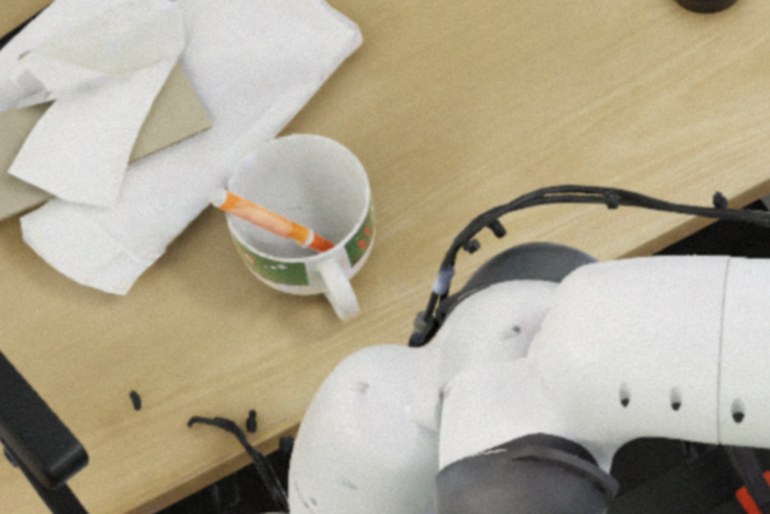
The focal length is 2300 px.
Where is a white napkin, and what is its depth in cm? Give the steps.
Location: (110, 89)
Edge pixels: (40, 187), (122, 4)
Apparent size = √((122 − 40)² + (187 − 4)²) = 201 px
Physical size ≈ 16.9 cm
Distance from the camera = focal length × physical size ÷ apparent size = 2300 × 16.9 ÷ 201 = 193.4 cm
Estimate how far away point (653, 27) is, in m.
1.991
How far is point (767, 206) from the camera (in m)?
2.671
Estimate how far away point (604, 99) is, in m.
1.962
